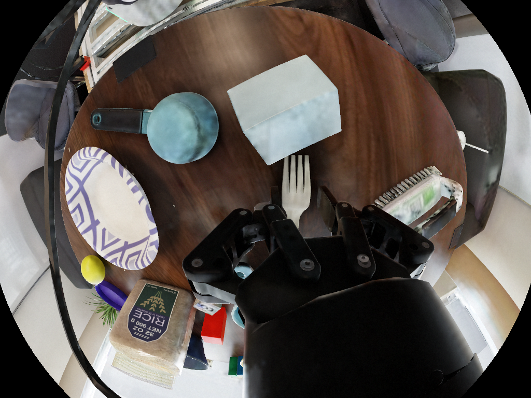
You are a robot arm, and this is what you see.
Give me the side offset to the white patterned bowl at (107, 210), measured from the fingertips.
232 mm to the left
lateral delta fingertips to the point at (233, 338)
98 mm to the left
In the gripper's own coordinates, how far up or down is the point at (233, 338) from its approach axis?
341 mm down
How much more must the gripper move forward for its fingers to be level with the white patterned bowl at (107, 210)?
around 8 mm
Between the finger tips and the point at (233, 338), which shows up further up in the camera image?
the finger tips
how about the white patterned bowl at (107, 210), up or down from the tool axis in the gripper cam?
down
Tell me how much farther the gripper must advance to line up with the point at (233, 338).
around 9 mm
